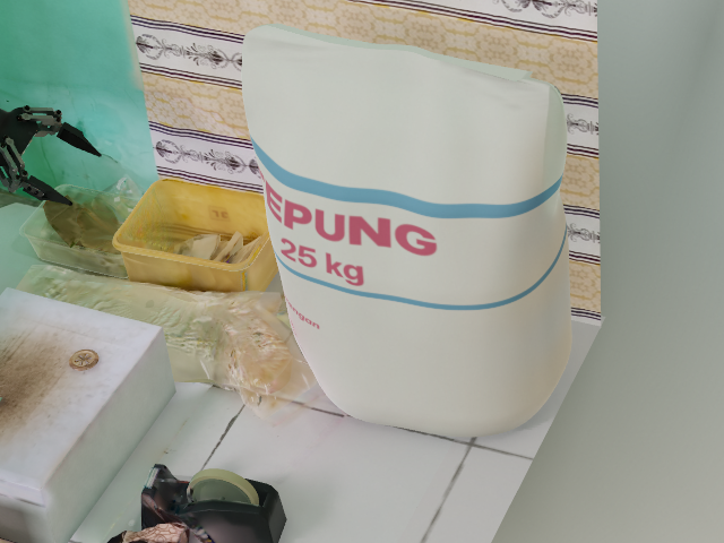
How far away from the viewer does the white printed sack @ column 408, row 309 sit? The white printed sack @ column 408, row 309 sits about 2.41 meters away.
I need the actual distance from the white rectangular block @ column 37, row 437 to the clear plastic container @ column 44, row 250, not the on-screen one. Somewhere around 0.47 meters.
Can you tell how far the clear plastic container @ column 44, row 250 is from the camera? 2.87 meters.
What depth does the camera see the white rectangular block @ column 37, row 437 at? Around 2.46 meters.
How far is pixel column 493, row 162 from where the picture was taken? Roughly 2.30 meters.
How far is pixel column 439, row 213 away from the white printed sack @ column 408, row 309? I'd say 0.15 meters.
